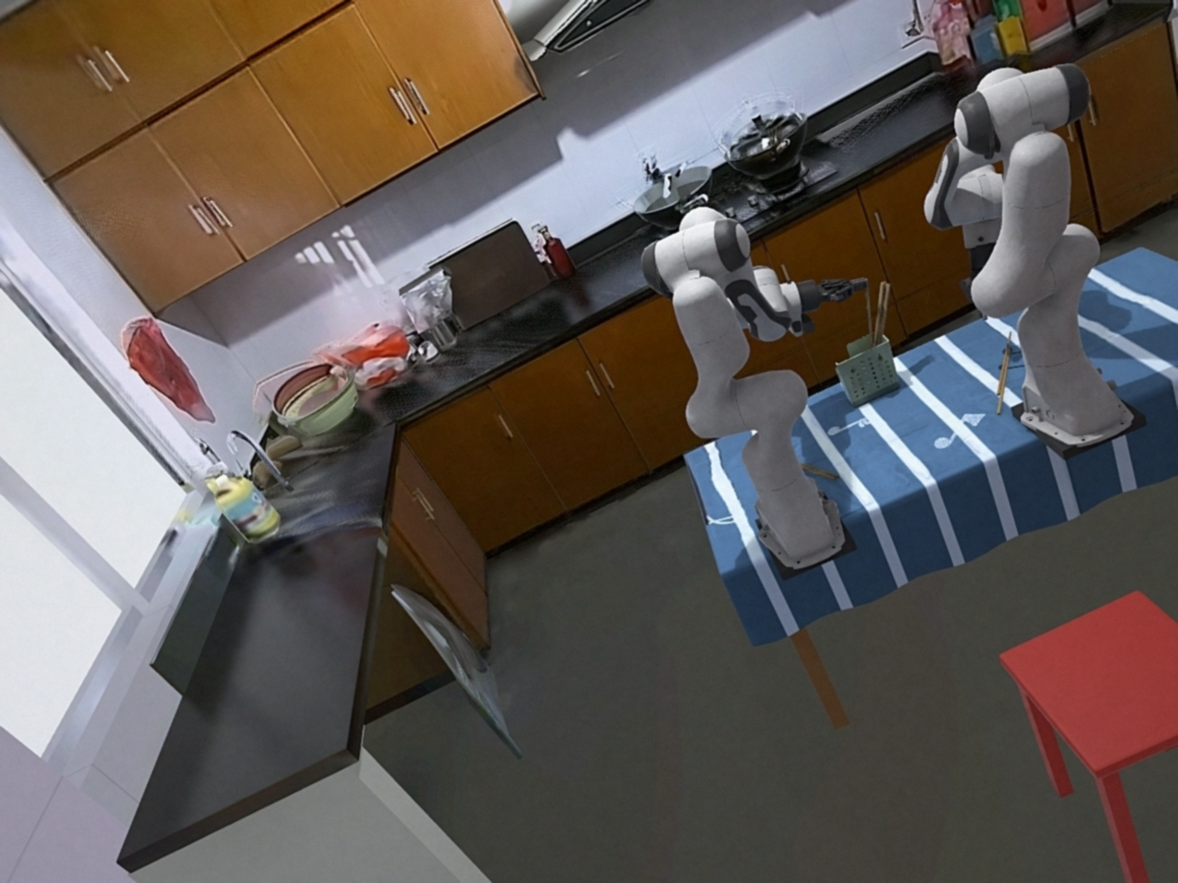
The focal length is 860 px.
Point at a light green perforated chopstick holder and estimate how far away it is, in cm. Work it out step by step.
Pixel: (860, 348)
Edge pixels: (839, 378), (891, 354)
Size in the image = sqrt((891 - 839)^2 + (378 - 354)^2) = 57 px
Actual size ≈ 13.9 cm
Distance from the camera = focal length * actual size / size in the image = 860 * 13.9 / 57 = 209.7 cm
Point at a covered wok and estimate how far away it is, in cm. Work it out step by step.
Pixel: (754, 154)
Edge pixels: (745, 172), (791, 111)
Size in the image = sqrt((791 - 745)^2 + (172 - 111)^2) = 76 px
Actual size ≈ 27.8 cm
Distance from the camera = focal length * actual size / size in the image = 860 * 27.8 / 76 = 314.6 cm
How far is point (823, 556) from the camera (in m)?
1.80
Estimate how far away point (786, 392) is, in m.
1.70
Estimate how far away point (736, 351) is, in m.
1.67
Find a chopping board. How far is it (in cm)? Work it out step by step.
Pixel: (484, 282)
Edge pixels: (471, 240), (508, 308)
Size in the image = sqrt((508 - 471)^2 + (308 - 240)^2) = 77 px
Actual size ≈ 32.2 cm
Distance from the camera = focal length * actual size / size in the image = 860 * 32.2 / 77 = 359.6 cm
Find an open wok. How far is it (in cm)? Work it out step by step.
Pixel: (662, 212)
Edge pixels: (645, 220), (711, 170)
Size in the image = sqrt((711 - 645)^2 + (220 - 170)^2) = 83 px
Actual size ≈ 32.4 cm
Distance from the camera = focal length * actual size / size in the image = 860 * 32.4 / 83 = 335.7 cm
